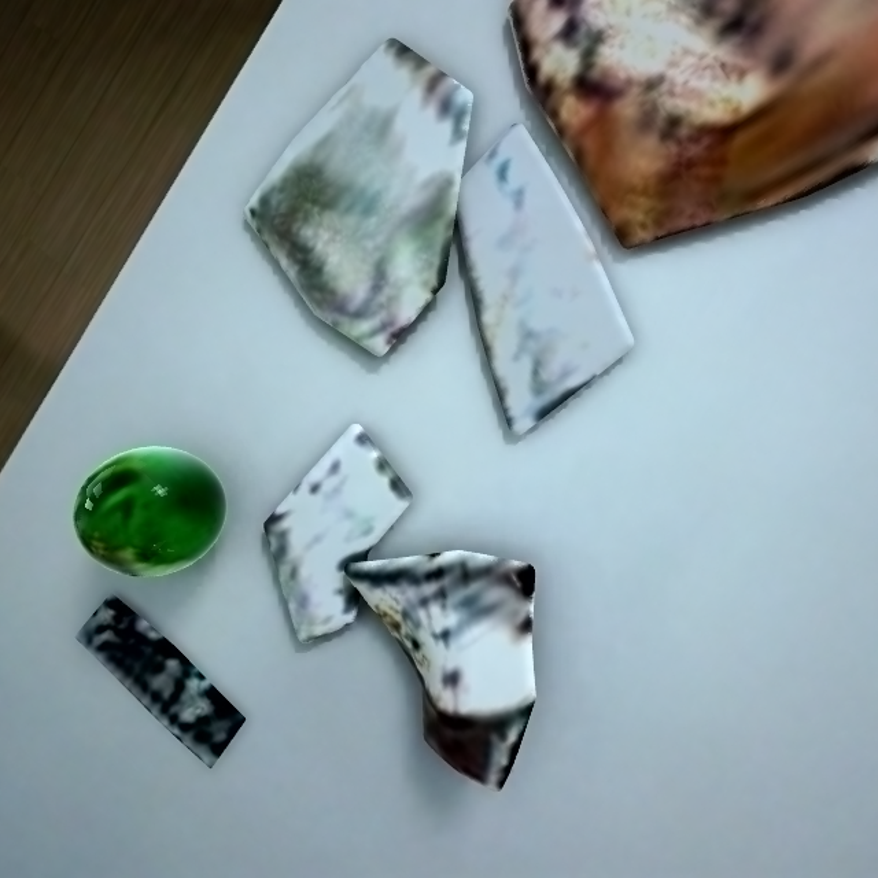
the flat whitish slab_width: 6 cm
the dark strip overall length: 11 cm
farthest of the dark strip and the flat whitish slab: The dark strip
